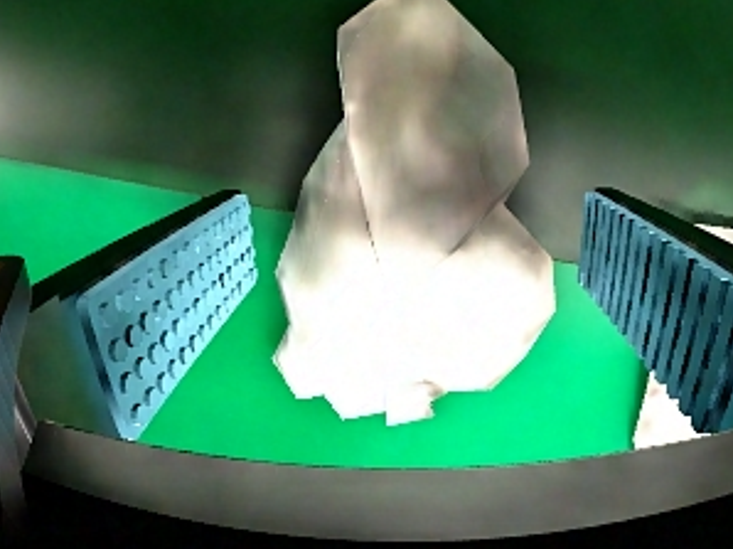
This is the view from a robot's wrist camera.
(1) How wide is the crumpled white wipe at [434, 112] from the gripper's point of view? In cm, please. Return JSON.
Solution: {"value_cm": 5.9}
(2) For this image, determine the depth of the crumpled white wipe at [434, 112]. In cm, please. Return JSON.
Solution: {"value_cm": 9.6}
